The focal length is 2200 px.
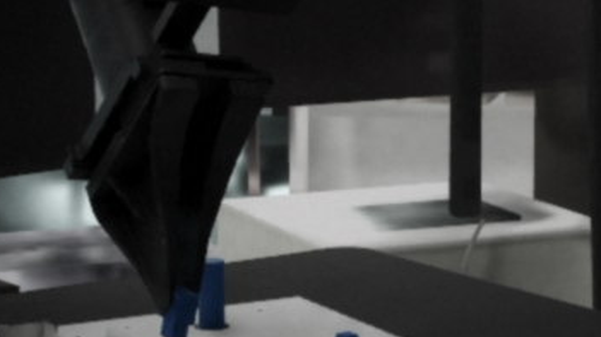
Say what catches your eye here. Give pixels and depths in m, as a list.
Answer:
- blue block (180, 319): 1.143 m

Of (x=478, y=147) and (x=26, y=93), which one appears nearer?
(x=26, y=93)

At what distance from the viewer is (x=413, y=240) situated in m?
2.674

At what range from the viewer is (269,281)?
1.535 m

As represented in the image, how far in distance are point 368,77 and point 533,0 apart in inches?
9.60

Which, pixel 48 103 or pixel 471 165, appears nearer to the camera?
pixel 48 103

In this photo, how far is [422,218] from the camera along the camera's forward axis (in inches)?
109.21

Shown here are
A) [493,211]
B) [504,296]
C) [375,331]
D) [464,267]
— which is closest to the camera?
[375,331]

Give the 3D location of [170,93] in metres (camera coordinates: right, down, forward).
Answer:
(-0.066, -0.038, 1.121)

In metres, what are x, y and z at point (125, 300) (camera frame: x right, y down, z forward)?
(-0.117, 0.088, 1.479)

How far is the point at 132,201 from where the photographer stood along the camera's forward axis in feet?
3.815

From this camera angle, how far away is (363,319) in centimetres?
142.2

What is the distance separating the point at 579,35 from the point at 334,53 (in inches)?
13.99

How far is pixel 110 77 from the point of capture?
1177 mm

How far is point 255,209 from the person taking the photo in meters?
2.882

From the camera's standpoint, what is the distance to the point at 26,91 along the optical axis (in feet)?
7.514

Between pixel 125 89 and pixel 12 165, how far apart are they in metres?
1.193

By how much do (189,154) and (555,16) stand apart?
1.733 meters
